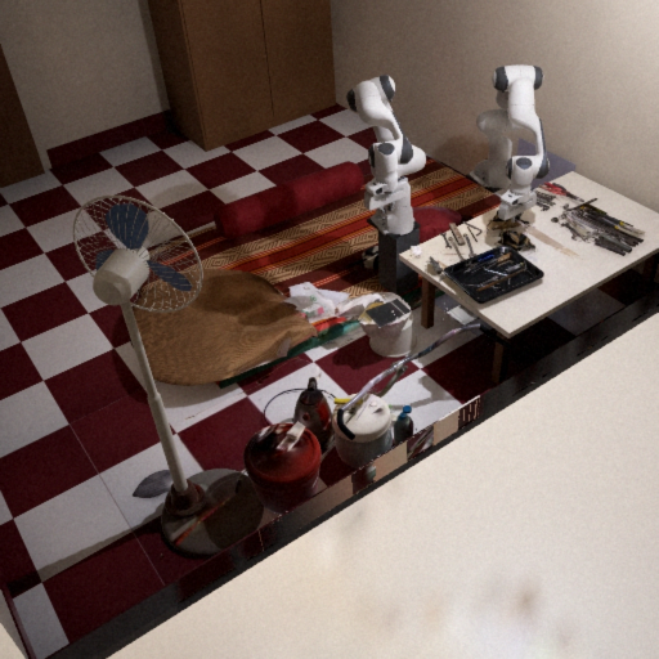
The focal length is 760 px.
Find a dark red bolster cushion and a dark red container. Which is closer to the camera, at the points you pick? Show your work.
Dark red bolster cushion: at (237, 215), depth: about 409.7 cm
Dark red container: at (282, 473), depth: about 273.5 cm
Comparison: 273.5 < 409.7
Closer to the camera: dark red container
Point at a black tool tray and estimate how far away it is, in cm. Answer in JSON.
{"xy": [460, 278], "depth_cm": 325.8}
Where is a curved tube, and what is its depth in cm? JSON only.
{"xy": [344, 408], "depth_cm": 282.6}
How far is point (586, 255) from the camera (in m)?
3.349
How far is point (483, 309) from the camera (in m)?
3.115
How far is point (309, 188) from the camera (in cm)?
425.5
